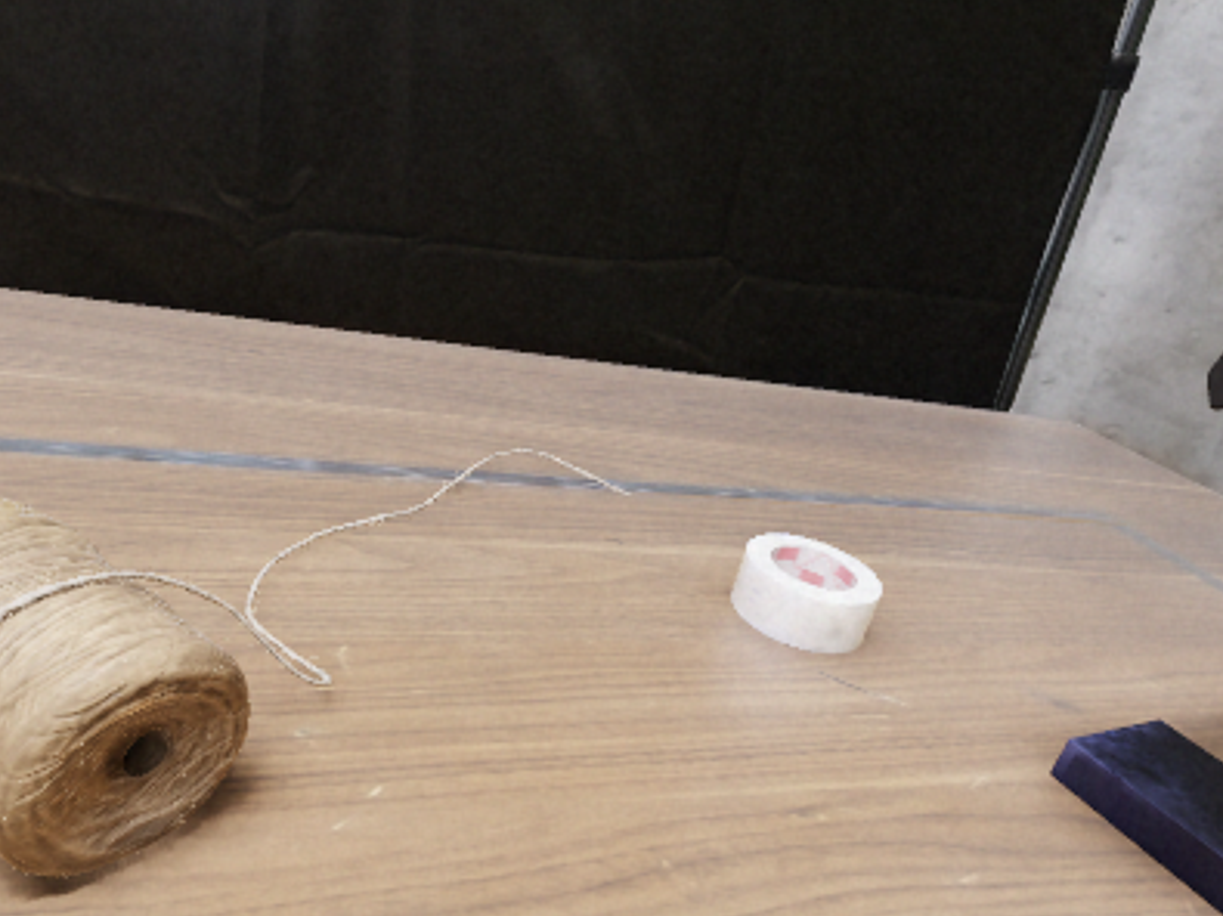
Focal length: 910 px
**4 cm: is the white tape roll wider than that?
A) No
B) Yes**
B

**Depth estimate for the white tape roll, please.
A) 29 cm
B) 42 cm**
B

